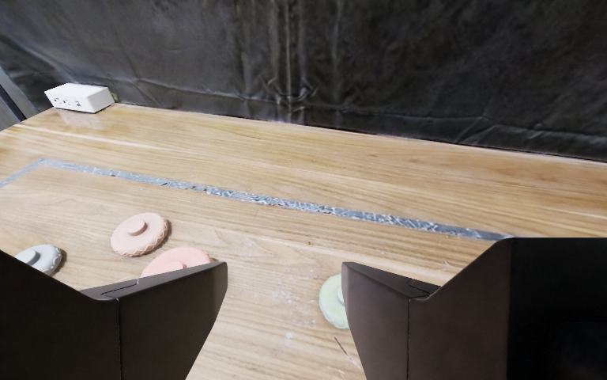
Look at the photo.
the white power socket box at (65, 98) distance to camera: 68 cm.
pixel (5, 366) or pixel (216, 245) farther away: Pixel (216, 245).
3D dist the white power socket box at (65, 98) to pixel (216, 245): 66 cm.
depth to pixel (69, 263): 36 cm.
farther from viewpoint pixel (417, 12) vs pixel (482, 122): Pixel (482, 122).
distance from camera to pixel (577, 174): 49 cm.
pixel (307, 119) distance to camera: 63 cm.
